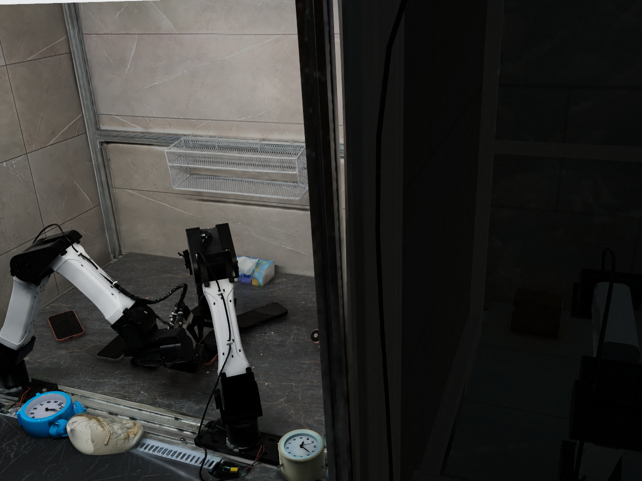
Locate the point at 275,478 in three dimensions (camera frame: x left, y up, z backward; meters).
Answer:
(0.087, -0.457, -1.225)

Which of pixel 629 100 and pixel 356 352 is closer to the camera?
pixel 356 352

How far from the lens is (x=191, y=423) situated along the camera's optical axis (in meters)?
1.40

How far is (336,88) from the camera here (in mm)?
695

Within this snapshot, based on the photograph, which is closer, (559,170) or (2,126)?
(559,170)

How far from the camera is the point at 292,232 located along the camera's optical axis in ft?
6.63

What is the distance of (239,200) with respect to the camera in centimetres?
204.8

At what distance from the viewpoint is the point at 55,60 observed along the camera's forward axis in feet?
6.43

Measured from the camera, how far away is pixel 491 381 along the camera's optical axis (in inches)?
58.38

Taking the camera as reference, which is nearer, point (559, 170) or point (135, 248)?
point (559, 170)

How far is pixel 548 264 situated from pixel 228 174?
99.7 cm

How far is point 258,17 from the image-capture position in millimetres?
1775

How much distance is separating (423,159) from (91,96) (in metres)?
1.44

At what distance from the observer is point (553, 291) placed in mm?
1777

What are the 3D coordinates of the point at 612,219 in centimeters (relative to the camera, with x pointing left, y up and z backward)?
(-75.2, 5.5, -164.4)

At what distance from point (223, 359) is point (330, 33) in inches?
31.04

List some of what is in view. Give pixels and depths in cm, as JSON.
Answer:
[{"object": "black phone", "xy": [260, 314], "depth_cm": 178.9}, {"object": "blue alarm clock", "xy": [42, 414], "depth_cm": 136.3}, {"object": "dark phone", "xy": [66, 322], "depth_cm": 179.3}, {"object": "box", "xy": [537, 320], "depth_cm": 163.1}]

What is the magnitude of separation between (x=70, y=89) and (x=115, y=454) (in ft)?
4.03
